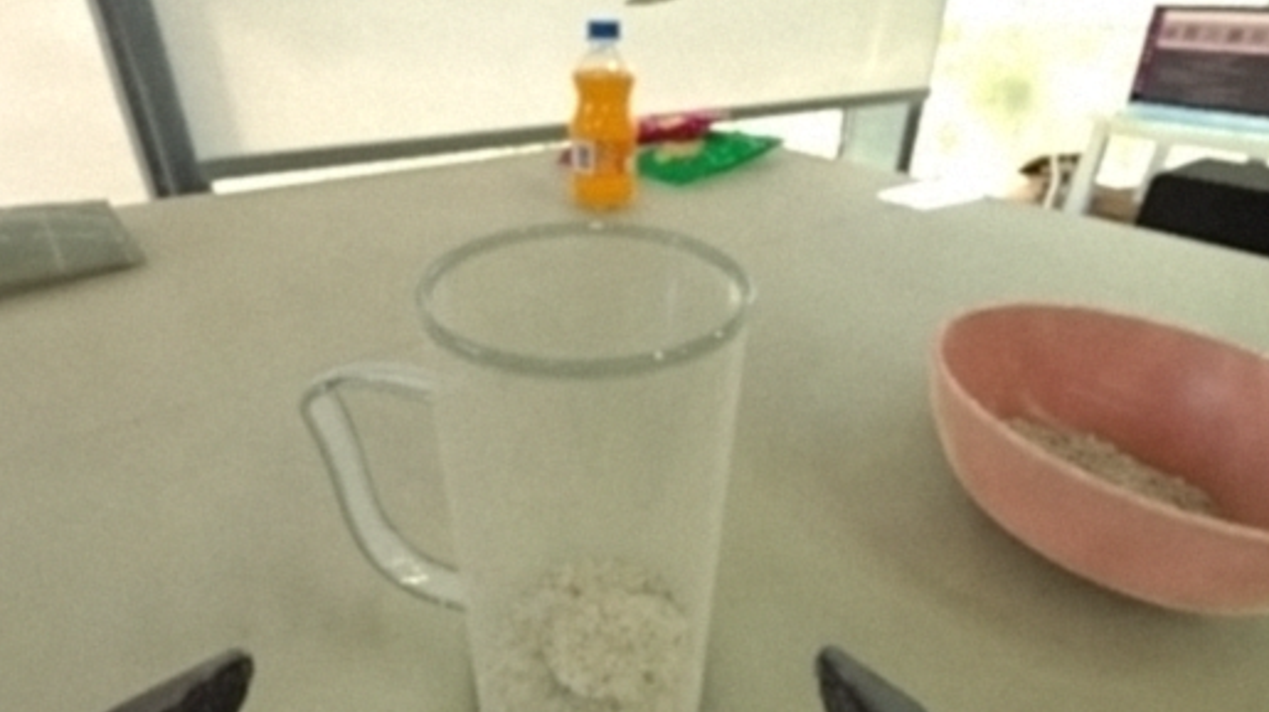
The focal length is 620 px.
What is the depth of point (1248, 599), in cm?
16.6
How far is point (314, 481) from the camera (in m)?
0.25
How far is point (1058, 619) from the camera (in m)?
0.19
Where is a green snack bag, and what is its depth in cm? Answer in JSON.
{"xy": [720, 144], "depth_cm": 69.8}
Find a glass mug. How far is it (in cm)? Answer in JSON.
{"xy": [565, 545], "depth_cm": 10.8}
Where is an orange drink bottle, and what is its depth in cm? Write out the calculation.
Position in the image: (614, 146)
Endpoints: (603, 39), (603, 206)
Size in pixels = 206 - 39 = 167 px
Actual size ≈ 14.0 cm
Depth = focal length · actual size / size in pixels = 620 · 14.0 / 167 = 52.0 cm
